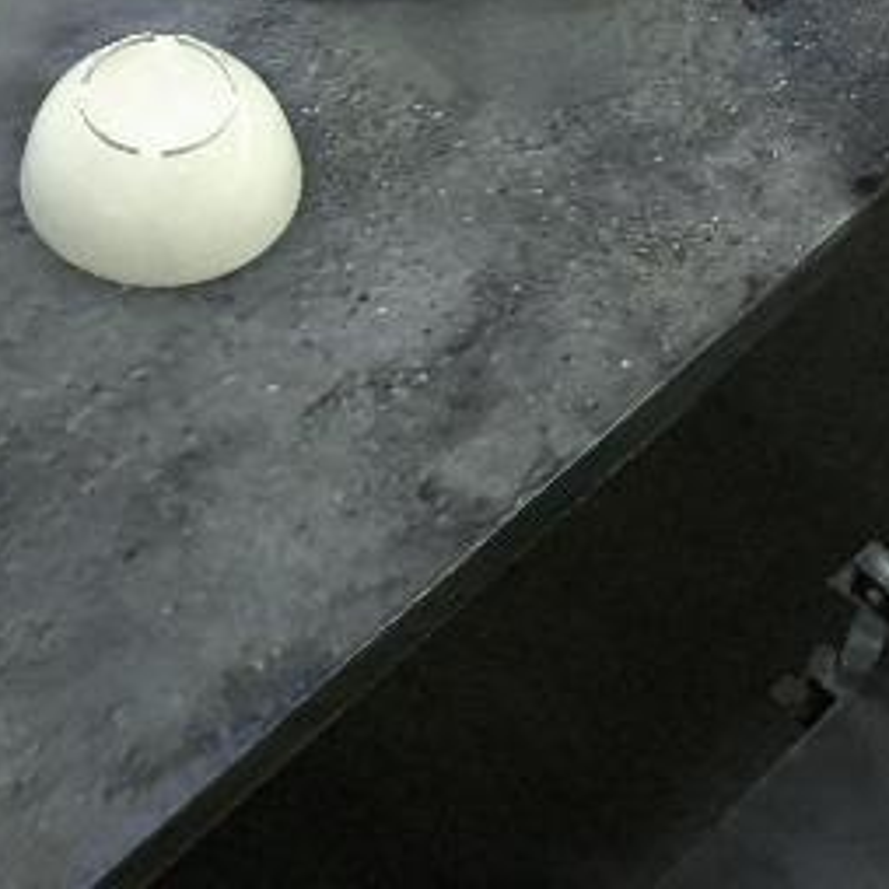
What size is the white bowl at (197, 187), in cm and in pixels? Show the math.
Actual span ≈ 12.9 cm
Edge pixels: (21, 161), (301, 161)
Span in pixels = 301 − 21 = 280 px
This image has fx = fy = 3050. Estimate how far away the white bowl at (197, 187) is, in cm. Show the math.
Depth = focal length × actual span ÷ span in pixels = 3050 × 12.9 ÷ 280 = 140.5 cm
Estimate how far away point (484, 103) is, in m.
1.47
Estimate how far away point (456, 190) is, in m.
1.44
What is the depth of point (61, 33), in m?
1.49
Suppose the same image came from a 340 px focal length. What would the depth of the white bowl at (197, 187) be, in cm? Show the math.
Depth = focal length × actual span ÷ span in pixels = 340 × 12.9 ÷ 280 = 15.7 cm
